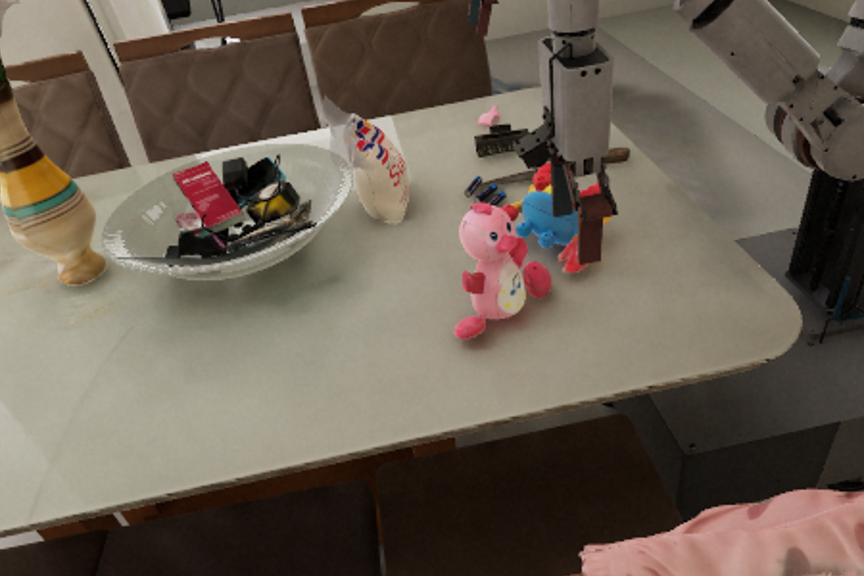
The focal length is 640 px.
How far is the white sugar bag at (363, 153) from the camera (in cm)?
103.5
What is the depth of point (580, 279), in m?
0.860
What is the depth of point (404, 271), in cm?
93.0
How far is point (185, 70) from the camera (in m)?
1.517
